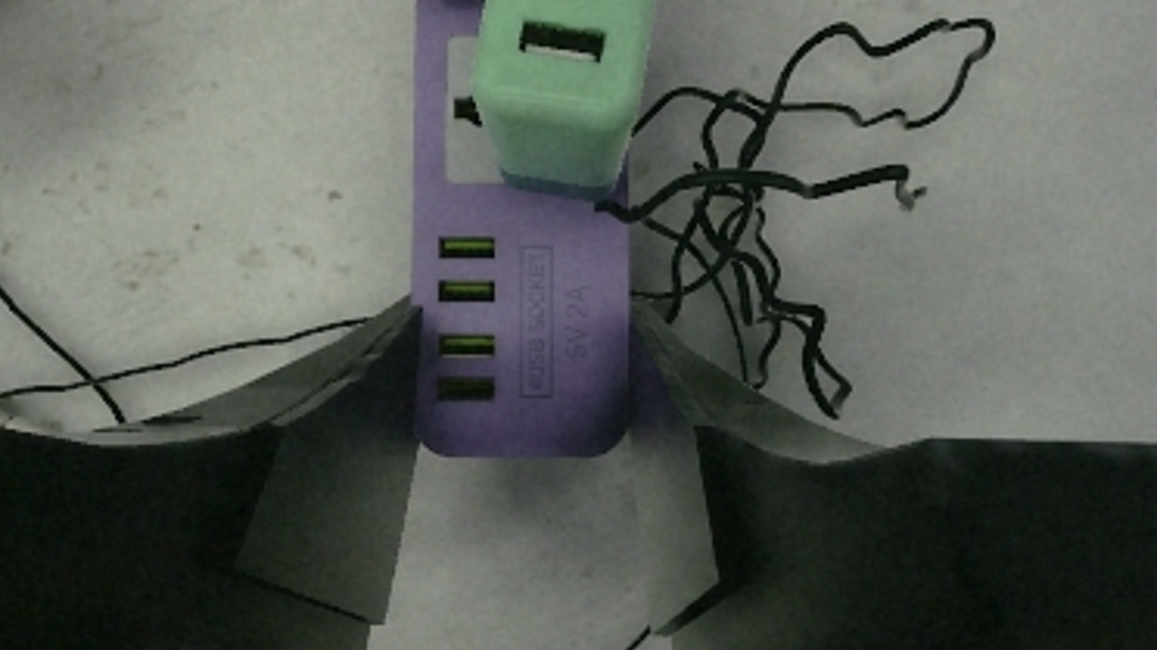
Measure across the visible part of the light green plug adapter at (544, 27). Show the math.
Actual size ≈ 2.6 cm
Opposite edges: (482, 17), (649, 45)
Size in pixels = √((649 − 482)² + (45 − 17)²) = 169 px
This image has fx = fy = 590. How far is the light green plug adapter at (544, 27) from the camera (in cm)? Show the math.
Depth = focal length × actual size / size in pixels = 590 × 2.6 / 169 = 9.1 cm
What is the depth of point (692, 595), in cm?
8.1
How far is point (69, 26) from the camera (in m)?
0.189
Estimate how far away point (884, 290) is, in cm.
17.6
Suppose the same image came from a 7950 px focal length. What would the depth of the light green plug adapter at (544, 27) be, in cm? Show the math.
Depth = focal length × actual size / size in pixels = 7950 × 2.6 / 169 = 122.3 cm
